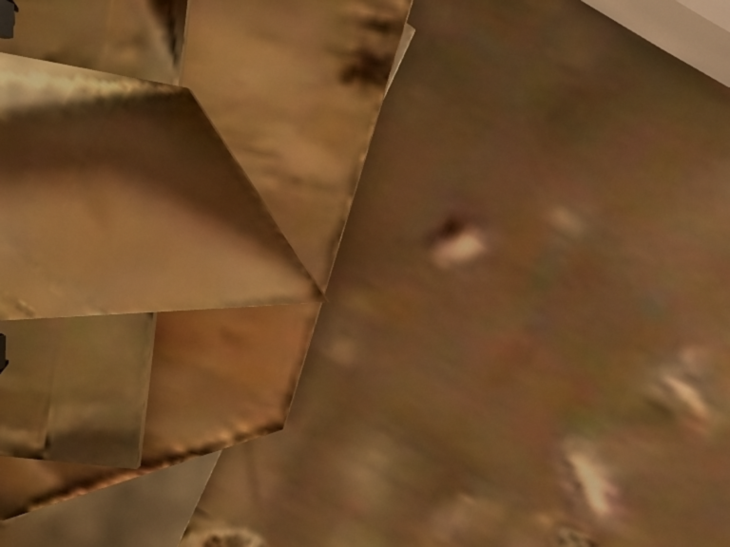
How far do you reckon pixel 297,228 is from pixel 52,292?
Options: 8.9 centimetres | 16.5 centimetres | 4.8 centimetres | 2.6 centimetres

4.8 centimetres

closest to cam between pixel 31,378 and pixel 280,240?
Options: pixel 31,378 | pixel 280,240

pixel 280,240

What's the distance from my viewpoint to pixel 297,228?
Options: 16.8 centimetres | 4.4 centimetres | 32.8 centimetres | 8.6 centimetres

16.8 centimetres

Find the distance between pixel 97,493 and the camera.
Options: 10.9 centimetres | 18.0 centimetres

18.0 centimetres

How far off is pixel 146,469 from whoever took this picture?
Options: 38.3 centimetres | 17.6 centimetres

17.6 centimetres

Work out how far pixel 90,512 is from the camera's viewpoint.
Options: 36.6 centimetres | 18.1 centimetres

18.1 centimetres

